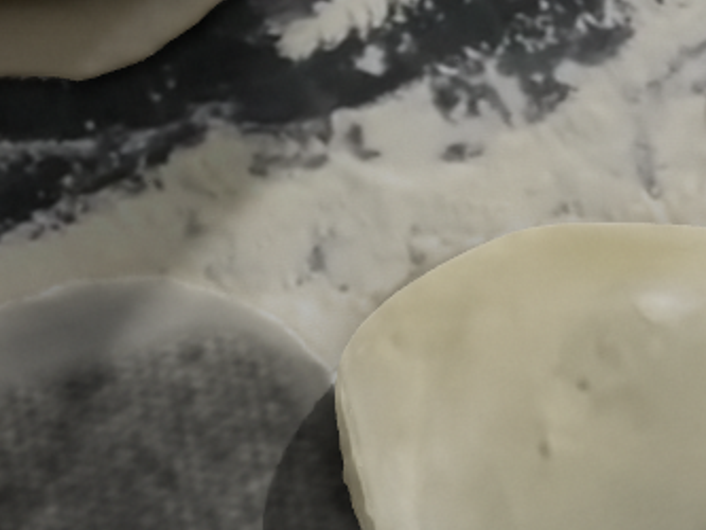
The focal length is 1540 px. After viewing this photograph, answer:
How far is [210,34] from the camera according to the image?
603mm

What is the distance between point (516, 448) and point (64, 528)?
0.166 m

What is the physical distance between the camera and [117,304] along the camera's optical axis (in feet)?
1.855

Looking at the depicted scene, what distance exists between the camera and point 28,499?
21.31 inches

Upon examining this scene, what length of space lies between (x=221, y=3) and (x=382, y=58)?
2.66 inches

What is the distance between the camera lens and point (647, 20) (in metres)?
0.598

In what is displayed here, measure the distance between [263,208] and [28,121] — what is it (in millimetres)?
97

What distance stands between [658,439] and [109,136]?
243mm

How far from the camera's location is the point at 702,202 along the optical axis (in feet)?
1.871

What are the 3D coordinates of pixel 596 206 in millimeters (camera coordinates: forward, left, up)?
(571, -91, 22)

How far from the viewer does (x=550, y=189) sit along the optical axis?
22.62 inches

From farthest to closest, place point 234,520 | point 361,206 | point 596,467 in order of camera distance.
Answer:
point 361,206, point 234,520, point 596,467

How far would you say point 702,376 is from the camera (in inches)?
18.94

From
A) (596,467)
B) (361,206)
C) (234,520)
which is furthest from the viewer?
(361,206)

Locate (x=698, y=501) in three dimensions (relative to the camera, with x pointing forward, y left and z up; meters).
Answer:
(0.476, -0.108, -0.074)

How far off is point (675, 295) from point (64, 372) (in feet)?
0.721

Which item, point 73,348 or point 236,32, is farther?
point 236,32

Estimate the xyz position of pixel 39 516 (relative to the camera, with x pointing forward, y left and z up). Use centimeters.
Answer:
(53.9, 10.9, -8.7)

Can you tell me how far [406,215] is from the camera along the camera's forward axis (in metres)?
0.573

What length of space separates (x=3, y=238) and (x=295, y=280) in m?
0.110

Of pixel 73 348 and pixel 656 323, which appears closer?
pixel 656 323

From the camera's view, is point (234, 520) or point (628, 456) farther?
point (234, 520)

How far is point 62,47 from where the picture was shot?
0.598m
